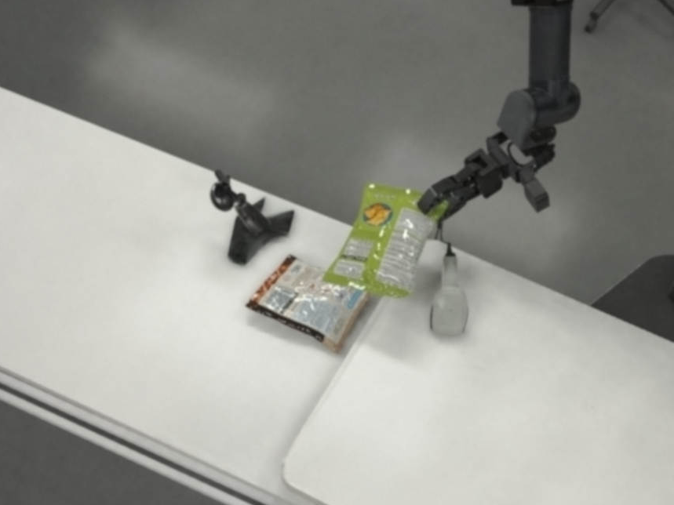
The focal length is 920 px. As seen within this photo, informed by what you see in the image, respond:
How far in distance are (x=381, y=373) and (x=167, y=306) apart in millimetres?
446

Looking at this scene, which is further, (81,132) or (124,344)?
(81,132)

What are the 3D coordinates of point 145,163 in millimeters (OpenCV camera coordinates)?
(-418, -195, 2036)

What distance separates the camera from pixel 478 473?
1566 mm

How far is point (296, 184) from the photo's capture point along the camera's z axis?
2964 millimetres

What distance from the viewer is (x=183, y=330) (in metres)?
1.777

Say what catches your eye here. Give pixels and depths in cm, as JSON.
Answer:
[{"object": "green snack bag", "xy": [387, 227], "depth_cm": 171.4}, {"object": "light grey handheld scanner", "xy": [453, 312], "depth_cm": 170.0}, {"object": "black scanner stand", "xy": [245, 232], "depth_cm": 189.5}]

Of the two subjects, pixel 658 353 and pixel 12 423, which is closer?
pixel 658 353

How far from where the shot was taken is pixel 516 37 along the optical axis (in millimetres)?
3446

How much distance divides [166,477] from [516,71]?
1908 millimetres

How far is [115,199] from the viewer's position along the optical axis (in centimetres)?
197.1

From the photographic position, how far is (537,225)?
2.885 m

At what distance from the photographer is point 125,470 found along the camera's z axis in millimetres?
2360

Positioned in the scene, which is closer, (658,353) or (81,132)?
(658,353)

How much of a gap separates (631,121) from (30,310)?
2209mm

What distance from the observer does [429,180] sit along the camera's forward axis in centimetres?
298.9

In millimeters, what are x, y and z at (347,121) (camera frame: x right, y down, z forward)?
(38, -450, 3147)

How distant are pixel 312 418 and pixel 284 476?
0.117 meters
